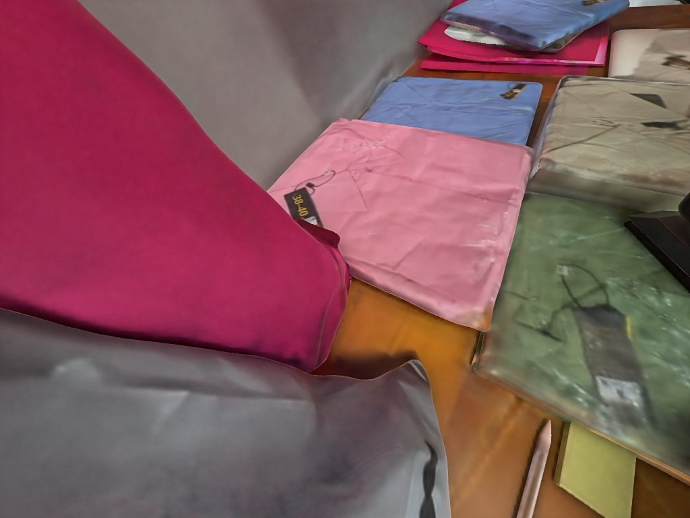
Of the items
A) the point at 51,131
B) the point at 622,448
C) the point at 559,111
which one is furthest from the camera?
the point at 559,111

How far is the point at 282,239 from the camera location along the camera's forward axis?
0.150m

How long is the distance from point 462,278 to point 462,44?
0.645m

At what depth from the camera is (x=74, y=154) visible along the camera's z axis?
0.071m

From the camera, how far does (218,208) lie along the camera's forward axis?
0.115m

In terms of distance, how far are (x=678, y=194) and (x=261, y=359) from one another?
394 millimetres

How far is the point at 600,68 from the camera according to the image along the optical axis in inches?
17.41

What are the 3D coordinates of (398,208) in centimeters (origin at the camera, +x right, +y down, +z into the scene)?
(6.3, -6.0, 27.4)

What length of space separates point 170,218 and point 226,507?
0.096 meters

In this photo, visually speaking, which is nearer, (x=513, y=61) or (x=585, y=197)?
(x=585, y=197)

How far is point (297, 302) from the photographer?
156 mm

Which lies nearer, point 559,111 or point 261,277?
point 261,277

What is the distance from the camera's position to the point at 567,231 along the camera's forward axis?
248 mm

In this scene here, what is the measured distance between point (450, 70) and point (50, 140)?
2.306 ft

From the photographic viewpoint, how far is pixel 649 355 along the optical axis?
7.08 inches

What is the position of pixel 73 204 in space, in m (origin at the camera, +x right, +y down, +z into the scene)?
(-0.081, -0.016, 0.069)

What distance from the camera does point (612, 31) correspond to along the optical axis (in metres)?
0.511
